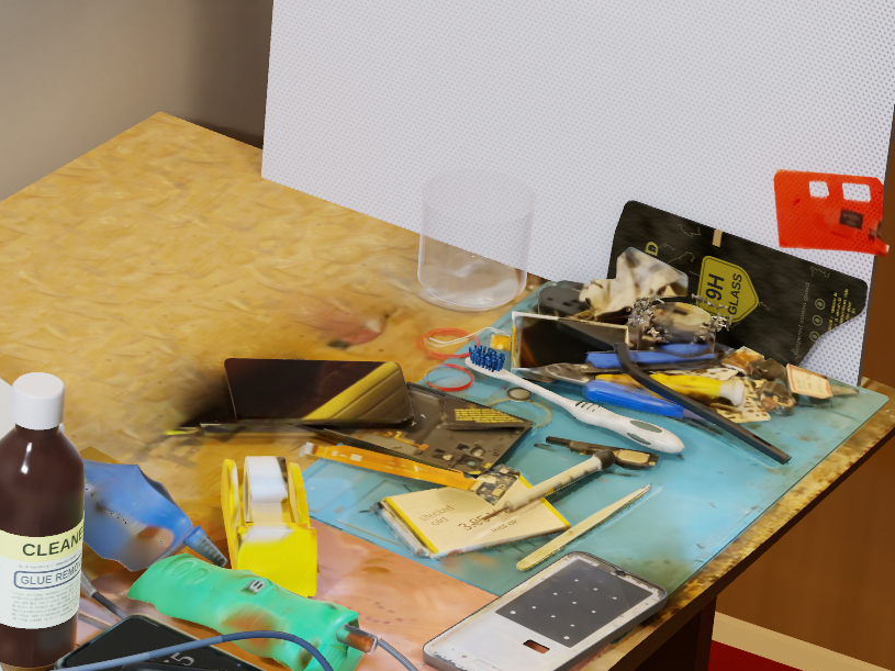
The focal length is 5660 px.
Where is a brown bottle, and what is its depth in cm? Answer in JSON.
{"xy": [41, 615], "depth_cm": 311.2}
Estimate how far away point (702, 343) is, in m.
3.448
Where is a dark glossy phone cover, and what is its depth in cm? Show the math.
Position in the image: (339, 390)
Edges: (230, 396), (409, 396)
Size in the image = 409 - 230 = 179 px
Real size ≈ 10.8 cm
Depth = focal length * real size / size in the image = 5660 * 10.8 / 179 = 341.5 cm
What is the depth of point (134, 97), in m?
3.694
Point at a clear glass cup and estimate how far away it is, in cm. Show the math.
Position in the image: (482, 267)
Edges: (420, 235), (531, 241)
Size in the image = sqrt((531 - 420)^2 + (241 - 235)^2) = 111 px
Real size ≈ 6.9 cm
Depth = focal length * real size / size in the image = 5660 * 6.9 / 111 = 351.8 cm
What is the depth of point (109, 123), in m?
3.680
